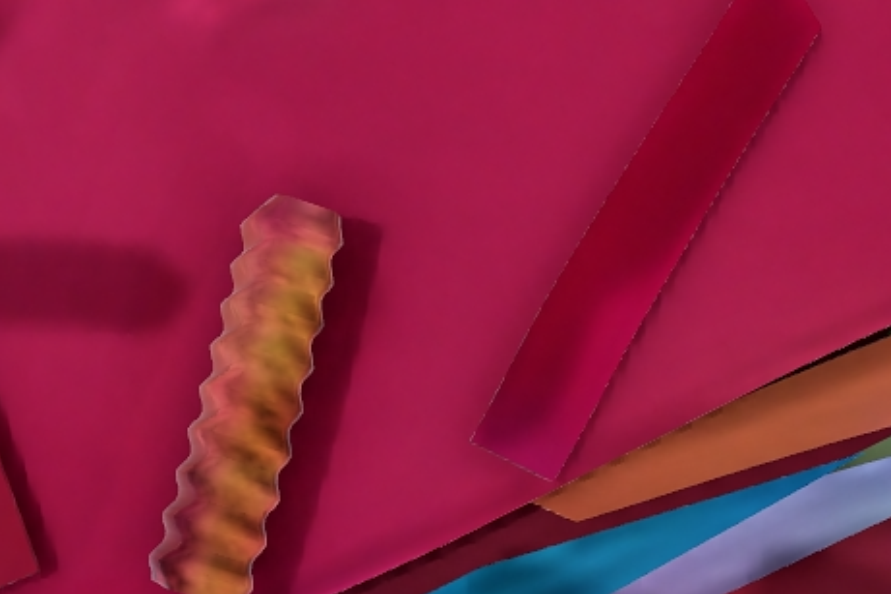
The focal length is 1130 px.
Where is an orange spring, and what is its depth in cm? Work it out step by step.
Position in the image: (215, 564)
Edges: (199, 385), (303, 414)
Apparent size = √((303 − 199)² + (414 − 385)²) = 108 px
Real size ≈ 1.7 cm
Depth = focal length × real size / apparent size = 1130 × 1.7 / 108 = 17.8 cm
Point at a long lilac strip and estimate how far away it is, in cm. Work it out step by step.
Position in the image: (760, 542)
Edges: (819, 479), (846, 537)
Apparent size = √((846 − 819)² + (537 − 479)²) = 64 px
Real size ≈ 1.0 cm
Depth = focal length × real size / apparent size = 1130 × 1.0 / 64 = 17.7 cm
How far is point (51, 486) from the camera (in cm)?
17.8
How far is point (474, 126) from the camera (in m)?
0.19
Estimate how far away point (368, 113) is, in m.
0.19
